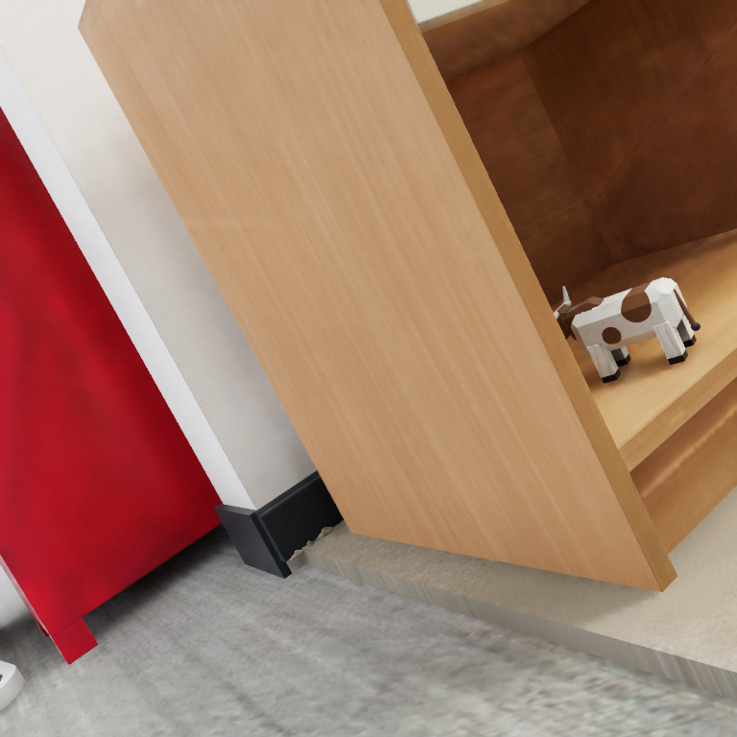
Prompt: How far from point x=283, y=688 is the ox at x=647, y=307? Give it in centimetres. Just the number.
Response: 31.5

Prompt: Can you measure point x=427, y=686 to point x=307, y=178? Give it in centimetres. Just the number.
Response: 28.1

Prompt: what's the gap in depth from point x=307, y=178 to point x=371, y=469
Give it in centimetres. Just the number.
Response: 11.9

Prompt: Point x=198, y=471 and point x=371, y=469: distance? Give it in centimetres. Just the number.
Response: 30.8

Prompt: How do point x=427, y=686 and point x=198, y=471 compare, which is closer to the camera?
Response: point x=427, y=686

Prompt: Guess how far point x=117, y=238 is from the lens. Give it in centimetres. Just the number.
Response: 61.5

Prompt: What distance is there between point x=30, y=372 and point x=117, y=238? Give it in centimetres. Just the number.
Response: 19.3

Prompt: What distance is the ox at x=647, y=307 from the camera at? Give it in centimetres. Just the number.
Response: 42.0

